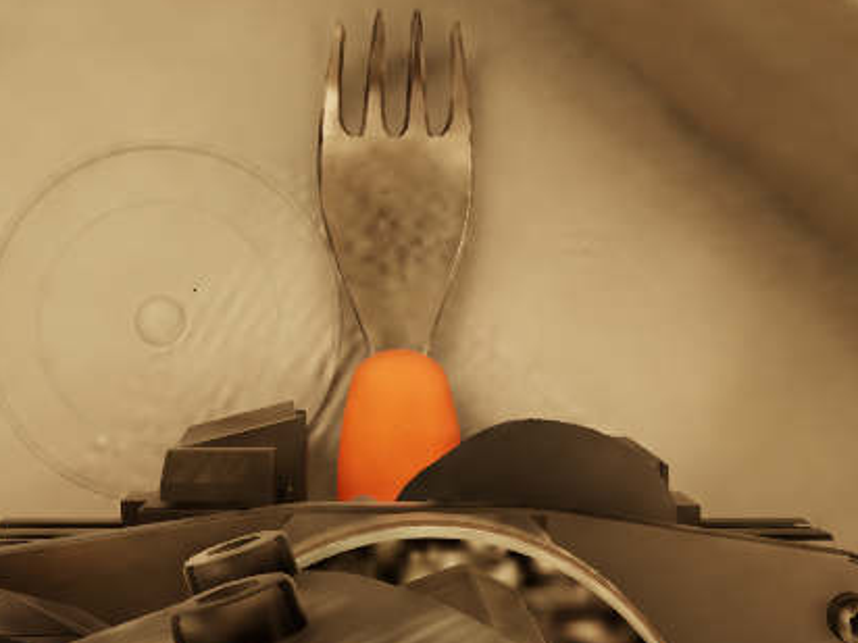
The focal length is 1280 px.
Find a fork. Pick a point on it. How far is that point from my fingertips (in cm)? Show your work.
Where the fingertips would meet: pixel (397, 500), depth ≈ 19.7 cm
Fork: pixel (409, 219), depth ≈ 20.1 cm
Forward = object depth - fingertip depth = 20.1 - 19.7 = 0.4 cm
Right of the fingertips ≈ 0.2 cm
Down from the fingertips ≈ -4.3 cm
Distance = √(forward² + right² + down²) = √(0.4² + 0.2² + (-4.3)²) = 4.3 cm
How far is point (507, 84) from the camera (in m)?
0.205
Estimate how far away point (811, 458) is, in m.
0.203
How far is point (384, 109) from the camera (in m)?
0.202
